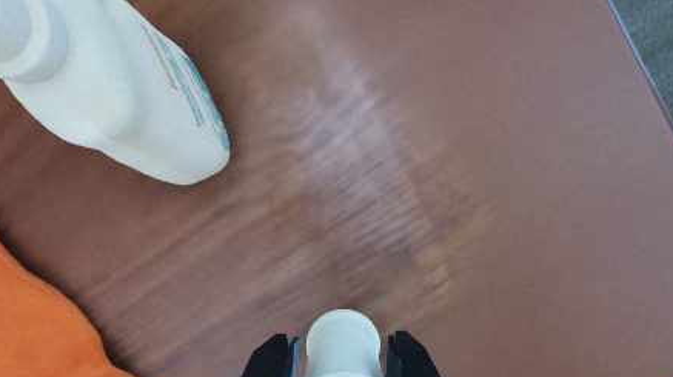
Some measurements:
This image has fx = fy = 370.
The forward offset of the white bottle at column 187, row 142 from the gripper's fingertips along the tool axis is 3.2 centimetres.
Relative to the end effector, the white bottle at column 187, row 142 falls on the left.
